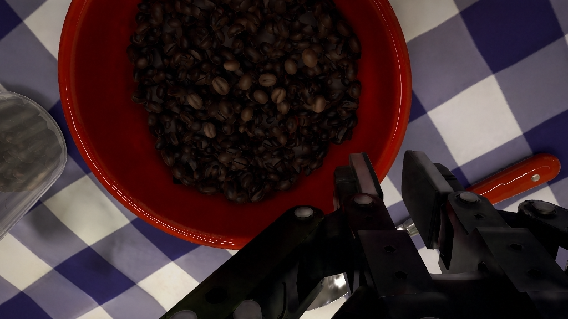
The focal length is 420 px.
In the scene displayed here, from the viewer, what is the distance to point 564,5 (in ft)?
0.736

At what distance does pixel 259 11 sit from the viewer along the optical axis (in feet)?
0.698

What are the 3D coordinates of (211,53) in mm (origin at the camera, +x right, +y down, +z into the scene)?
(-39, -57, 225)

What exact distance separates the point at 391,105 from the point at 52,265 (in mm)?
269

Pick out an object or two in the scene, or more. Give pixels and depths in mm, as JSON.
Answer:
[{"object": "spoon", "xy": [542, 173], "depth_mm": 253}]

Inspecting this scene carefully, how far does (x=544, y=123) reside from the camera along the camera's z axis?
0.252 metres

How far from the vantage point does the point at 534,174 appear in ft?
0.829

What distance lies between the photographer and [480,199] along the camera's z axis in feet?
0.406

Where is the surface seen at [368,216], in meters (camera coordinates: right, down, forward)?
(0.024, 0.016, 0.117)

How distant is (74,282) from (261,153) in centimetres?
18.6

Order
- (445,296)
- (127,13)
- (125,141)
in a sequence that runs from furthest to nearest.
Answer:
(125,141) → (127,13) → (445,296)

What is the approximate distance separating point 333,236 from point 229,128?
13.3 centimetres

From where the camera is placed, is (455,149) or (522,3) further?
(455,149)

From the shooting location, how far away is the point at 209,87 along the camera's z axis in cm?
23.3

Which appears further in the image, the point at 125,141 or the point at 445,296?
the point at 125,141

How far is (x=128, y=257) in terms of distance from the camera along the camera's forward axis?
11.96 inches

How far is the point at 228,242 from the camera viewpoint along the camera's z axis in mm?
227

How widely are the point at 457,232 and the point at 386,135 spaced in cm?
9.3
